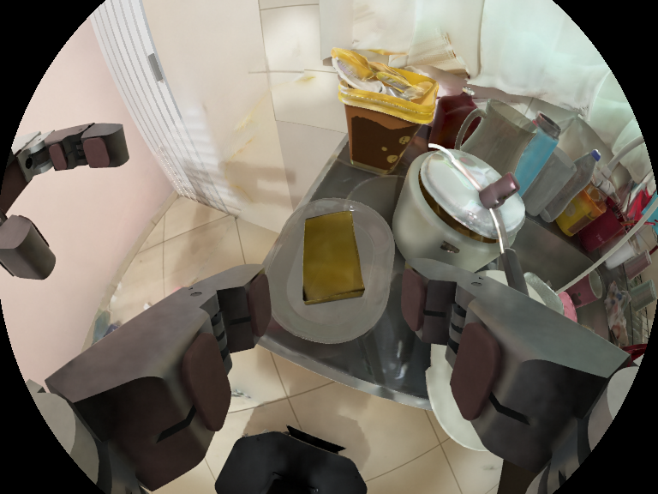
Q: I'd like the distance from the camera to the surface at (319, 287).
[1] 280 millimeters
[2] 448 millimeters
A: 1
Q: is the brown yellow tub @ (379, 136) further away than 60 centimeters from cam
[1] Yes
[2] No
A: 2
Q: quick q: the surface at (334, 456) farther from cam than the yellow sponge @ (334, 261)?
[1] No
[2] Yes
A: 2
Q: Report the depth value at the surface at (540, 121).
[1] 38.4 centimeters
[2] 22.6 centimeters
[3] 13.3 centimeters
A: 2
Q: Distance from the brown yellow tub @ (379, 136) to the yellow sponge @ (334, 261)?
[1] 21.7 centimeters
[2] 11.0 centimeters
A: 1
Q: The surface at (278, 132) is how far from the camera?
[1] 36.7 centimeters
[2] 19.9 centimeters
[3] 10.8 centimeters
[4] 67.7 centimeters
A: 4
